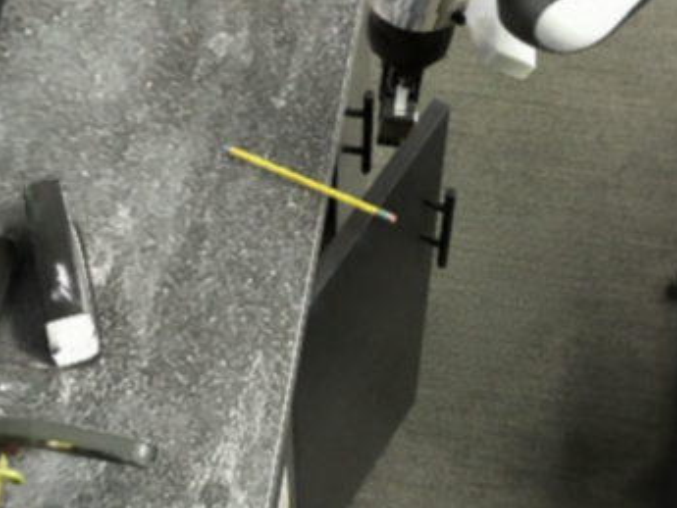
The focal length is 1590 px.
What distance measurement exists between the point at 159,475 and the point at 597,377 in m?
1.143

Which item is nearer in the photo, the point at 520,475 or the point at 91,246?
the point at 91,246

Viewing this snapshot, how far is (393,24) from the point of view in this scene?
4.231 ft

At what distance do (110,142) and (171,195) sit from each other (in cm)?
8.8

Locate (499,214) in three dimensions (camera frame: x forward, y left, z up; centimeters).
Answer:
(252.5, -25.4, 6.2)

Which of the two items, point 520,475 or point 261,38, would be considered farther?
point 520,475

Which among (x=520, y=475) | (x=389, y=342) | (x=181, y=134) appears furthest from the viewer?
(x=520, y=475)

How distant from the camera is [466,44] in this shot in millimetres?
2692

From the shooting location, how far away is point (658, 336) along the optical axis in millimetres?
2421

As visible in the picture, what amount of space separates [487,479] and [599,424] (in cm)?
18.9

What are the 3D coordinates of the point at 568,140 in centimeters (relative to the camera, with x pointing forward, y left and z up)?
(259.7, -37.3, 18.5)

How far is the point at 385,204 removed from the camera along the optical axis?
1.582m

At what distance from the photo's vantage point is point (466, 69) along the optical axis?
2.666 meters

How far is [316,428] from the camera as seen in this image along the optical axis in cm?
178.3

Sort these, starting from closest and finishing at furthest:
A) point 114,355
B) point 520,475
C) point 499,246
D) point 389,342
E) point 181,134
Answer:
point 114,355 < point 181,134 < point 389,342 < point 520,475 < point 499,246

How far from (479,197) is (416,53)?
1.231 meters

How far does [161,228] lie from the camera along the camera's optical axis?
1.504 meters

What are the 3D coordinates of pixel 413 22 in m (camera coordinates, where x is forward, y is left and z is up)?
(1.281, -0.060, 0.186)

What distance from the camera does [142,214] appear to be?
4.957 feet

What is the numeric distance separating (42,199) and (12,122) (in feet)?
0.507

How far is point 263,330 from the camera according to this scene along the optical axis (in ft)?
4.759

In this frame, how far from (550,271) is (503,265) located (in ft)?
0.239

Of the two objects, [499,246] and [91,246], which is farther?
[499,246]
